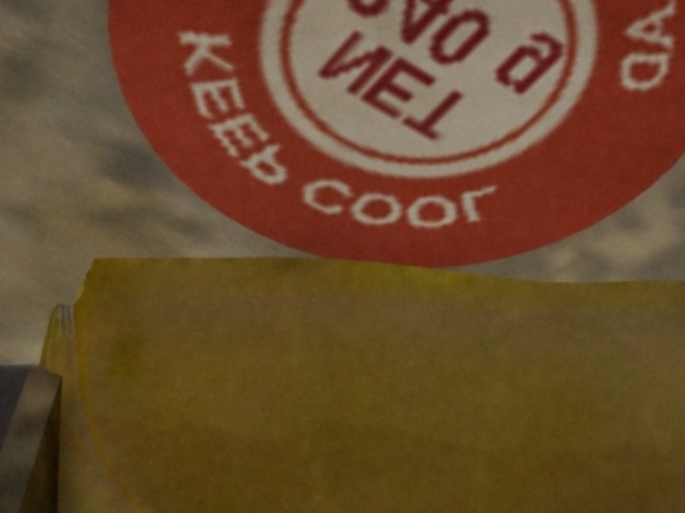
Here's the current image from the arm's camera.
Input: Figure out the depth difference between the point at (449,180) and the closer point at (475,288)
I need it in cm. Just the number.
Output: 3.2
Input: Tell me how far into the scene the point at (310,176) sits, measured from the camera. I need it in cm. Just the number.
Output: 11.0
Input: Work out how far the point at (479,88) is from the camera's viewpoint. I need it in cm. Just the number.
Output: 10.2
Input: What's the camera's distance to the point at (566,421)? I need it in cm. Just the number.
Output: 7.6
